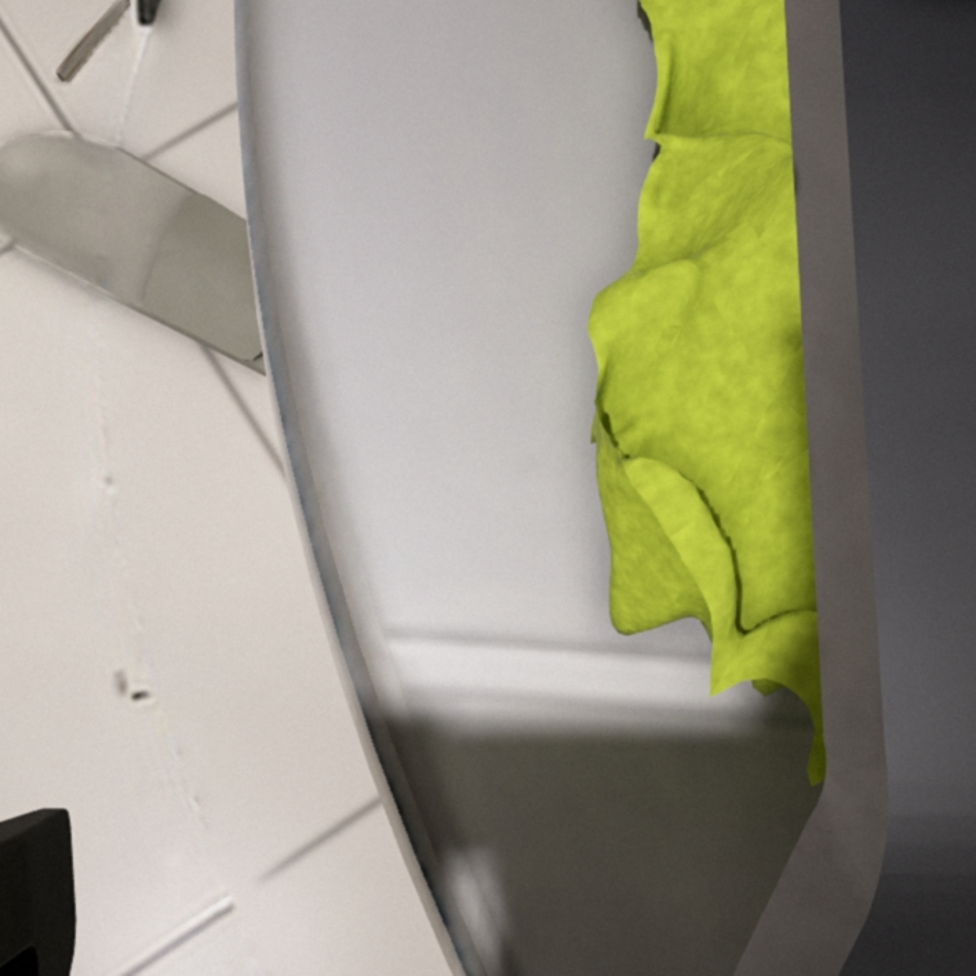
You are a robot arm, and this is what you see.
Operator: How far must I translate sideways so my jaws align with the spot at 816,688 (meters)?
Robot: 0.040 meters right
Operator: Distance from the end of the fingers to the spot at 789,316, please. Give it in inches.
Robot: 4.2 inches
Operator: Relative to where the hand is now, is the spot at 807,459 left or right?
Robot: right
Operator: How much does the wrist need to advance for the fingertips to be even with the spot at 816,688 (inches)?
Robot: 2.5 inches
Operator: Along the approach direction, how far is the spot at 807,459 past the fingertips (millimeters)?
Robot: 86 millimeters
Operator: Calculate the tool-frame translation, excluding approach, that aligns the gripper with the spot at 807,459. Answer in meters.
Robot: 0.043 meters right, 0.018 meters up
